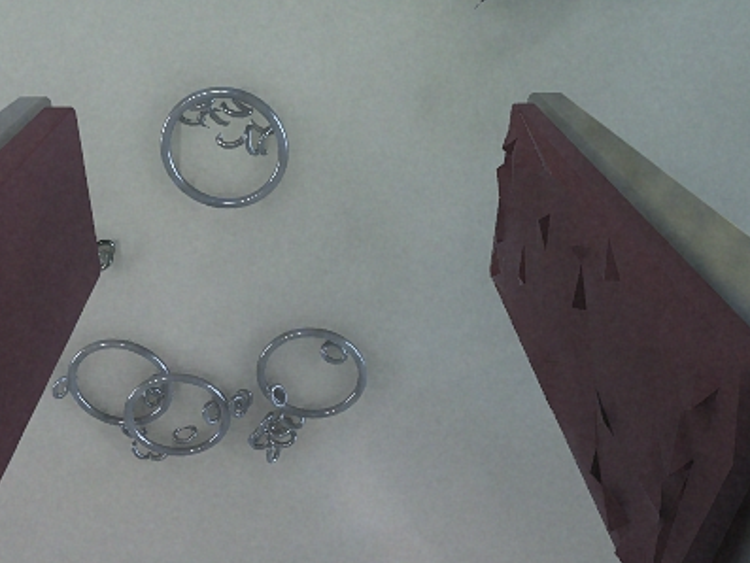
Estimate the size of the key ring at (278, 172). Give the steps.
Actual span ≈ 2.6 cm
Edges: (161, 148), (289, 148)
Span in pixels = 289 - 161 = 128 px
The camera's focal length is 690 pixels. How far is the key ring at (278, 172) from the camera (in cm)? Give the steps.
Distance = focal length × actual span / span in pixels = 690 × 2.6 / 128 = 14.0 cm
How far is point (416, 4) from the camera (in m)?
0.125
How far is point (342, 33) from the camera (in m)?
0.128
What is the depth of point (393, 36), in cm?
12.8
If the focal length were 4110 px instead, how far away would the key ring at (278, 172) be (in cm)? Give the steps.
Distance = focal length × actual span / span in pixels = 4110 × 2.6 / 128 = 83.5 cm
